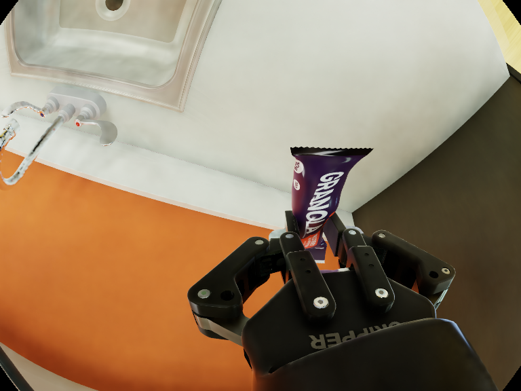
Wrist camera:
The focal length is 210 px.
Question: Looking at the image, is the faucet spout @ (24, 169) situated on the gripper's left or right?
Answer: left

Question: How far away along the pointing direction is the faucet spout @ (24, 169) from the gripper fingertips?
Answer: 0.019 m

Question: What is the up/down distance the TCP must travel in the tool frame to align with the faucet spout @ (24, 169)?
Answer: 0.052 m up

